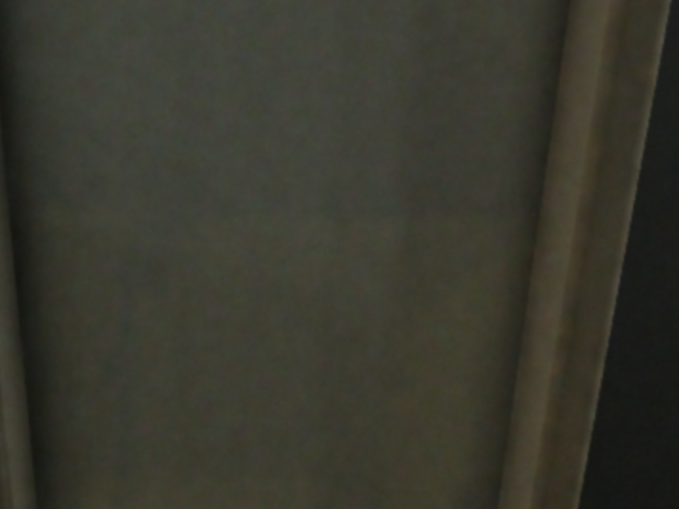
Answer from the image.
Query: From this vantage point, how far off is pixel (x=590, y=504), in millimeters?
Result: Looks like 1378 millimeters.
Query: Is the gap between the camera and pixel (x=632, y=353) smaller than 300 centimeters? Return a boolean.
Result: true
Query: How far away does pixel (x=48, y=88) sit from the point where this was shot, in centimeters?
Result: Looks like 5.6 centimeters.
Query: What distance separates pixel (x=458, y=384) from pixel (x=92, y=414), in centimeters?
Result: Estimated: 1.9 centimeters.
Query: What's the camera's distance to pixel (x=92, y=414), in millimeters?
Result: Depth: 66 millimeters.
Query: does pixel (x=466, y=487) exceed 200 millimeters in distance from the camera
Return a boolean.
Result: false
